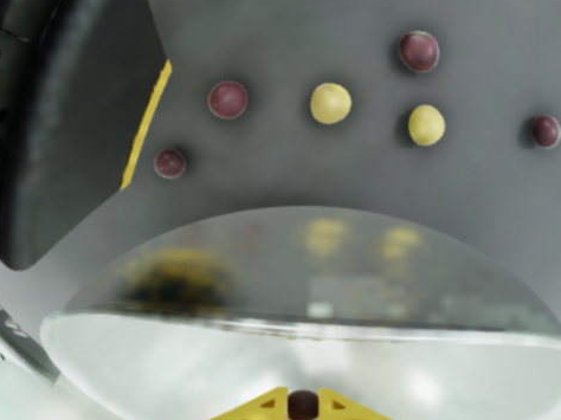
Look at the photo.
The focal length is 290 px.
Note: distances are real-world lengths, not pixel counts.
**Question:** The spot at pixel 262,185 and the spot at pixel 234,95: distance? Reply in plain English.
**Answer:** From the spot at pixel 262,185 to the spot at pixel 234,95 it is 4.4 centimeters.

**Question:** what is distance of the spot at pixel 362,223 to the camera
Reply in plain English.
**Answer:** The distance from the camera to the spot at pixel 362,223 is 5.7 centimeters.

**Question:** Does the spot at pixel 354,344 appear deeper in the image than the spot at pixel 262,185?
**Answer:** yes

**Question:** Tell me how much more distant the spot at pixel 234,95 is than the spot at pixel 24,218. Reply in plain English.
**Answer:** Relative to the camera, the spot at pixel 234,95 is deeper than the spot at pixel 24,218 by 6.1 centimeters.

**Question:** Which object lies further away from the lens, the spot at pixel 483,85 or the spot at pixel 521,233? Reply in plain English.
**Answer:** Of the spot at pixel 483,85 and the spot at pixel 521,233, the one farther from the camera is the spot at pixel 521,233.

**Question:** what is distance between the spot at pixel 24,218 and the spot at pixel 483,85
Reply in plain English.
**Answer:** The vector from the spot at pixel 24,218 to the spot at pixel 483,85 has a length of 14.4 centimeters.

